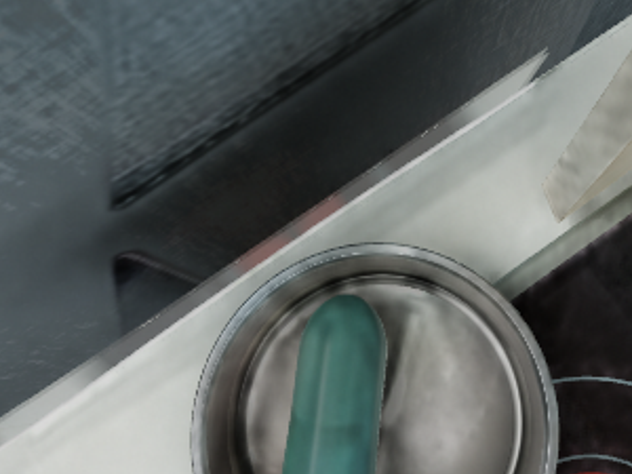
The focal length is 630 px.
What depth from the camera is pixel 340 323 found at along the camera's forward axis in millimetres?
171

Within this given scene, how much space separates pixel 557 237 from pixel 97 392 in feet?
0.512

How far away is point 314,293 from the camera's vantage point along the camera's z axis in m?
0.198

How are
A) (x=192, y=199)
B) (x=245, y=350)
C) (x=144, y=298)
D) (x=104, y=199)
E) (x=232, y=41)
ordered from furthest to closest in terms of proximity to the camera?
(x=144, y=298), (x=192, y=199), (x=104, y=199), (x=232, y=41), (x=245, y=350)

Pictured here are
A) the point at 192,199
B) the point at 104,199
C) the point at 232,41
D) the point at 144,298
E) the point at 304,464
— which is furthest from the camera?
the point at 144,298

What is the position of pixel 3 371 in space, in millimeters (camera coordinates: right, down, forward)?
(-178, 79, 387)

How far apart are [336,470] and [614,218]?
11.5 centimetres

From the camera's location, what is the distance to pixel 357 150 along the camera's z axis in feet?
1.359

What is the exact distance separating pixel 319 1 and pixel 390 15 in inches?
2.09

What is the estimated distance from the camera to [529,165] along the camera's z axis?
202mm

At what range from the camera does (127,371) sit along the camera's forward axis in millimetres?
210

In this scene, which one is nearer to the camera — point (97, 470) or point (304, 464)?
point (304, 464)

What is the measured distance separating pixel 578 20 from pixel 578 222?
317 millimetres

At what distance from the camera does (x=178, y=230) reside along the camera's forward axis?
0.359 m

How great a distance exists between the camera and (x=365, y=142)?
410 mm

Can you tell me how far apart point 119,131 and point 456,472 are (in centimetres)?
17.3

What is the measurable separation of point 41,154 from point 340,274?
118 millimetres

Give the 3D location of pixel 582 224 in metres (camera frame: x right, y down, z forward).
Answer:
(0.085, -0.004, 0.192)

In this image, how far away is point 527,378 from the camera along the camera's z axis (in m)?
0.173

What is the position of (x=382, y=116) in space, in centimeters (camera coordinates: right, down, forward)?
(4.2, -7.4, 39.0)

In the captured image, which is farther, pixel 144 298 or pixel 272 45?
pixel 144 298

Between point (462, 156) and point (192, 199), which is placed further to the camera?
point (192, 199)

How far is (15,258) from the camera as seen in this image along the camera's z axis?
286 mm
